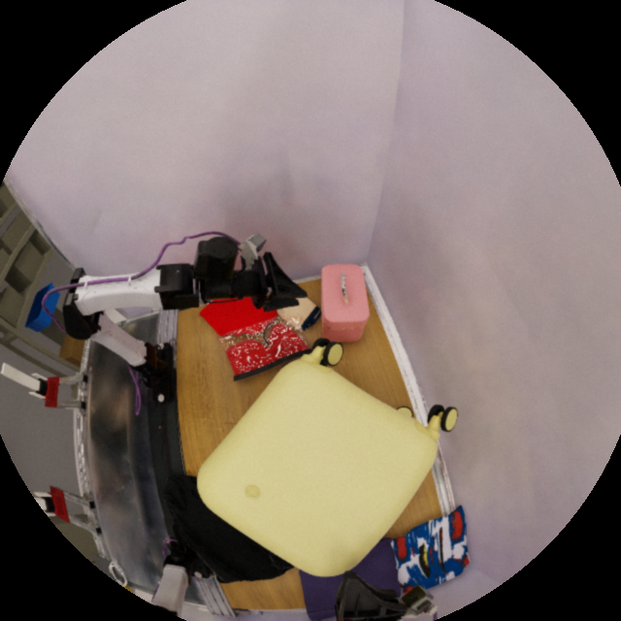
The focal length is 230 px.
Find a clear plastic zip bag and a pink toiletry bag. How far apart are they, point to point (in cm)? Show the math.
Clear plastic zip bag: at (257, 354), depth ~ 65.2 cm
Pink toiletry bag: at (348, 310), depth ~ 59.4 cm
Difference across the image ~ 28.6 cm
Depth difference = 65.2 - 59.4 = 5.8 cm
Straight-line distance = sqrt(difference across the image**2 + depth difference**2) = sqrt(28.6**2 + 5.8**2) = 29.2 cm
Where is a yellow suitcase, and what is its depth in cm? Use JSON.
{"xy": [337, 481], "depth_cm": 31.5}
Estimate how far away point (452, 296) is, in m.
0.439
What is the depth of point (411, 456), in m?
0.327
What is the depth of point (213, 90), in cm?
27.9
